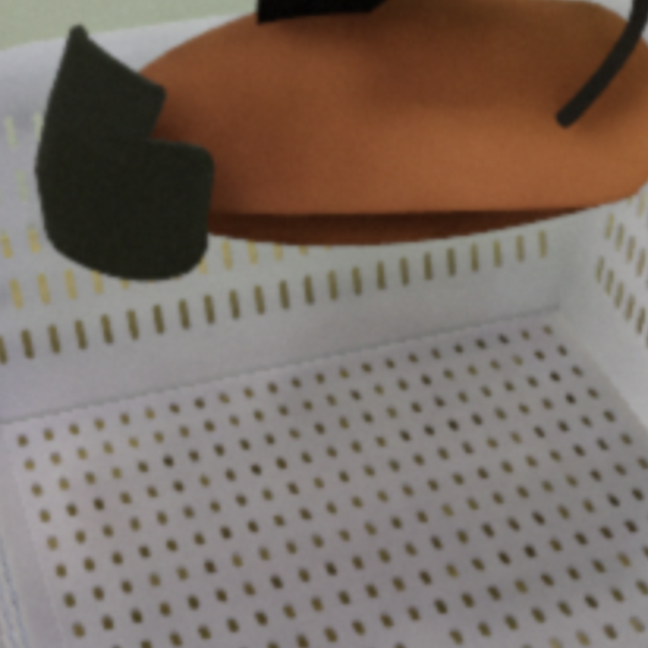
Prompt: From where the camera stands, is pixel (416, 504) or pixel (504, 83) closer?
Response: Pixel (504, 83)

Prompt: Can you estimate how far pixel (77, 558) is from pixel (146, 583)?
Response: ~22mm

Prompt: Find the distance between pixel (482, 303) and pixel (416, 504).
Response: ~97mm

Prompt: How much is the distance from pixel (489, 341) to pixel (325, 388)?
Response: ~56mm

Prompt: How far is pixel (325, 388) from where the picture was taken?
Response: ~582mm

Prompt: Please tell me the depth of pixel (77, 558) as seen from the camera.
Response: ~523mm

